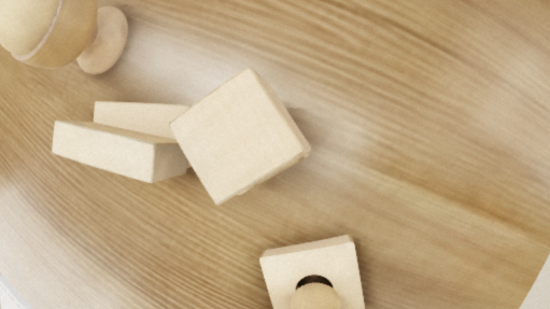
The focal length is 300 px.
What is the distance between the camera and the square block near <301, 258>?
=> The depth is 131 mm.
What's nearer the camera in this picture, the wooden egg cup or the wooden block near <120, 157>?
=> The wooden block is closer to the camera.
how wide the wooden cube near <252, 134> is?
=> 33 mm
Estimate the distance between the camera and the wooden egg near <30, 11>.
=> It's about 72 mm away.
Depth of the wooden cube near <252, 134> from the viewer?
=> It's roughly 81 mm from the lens.
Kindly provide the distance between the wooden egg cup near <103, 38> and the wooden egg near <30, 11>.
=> That's roughly 57 mm.
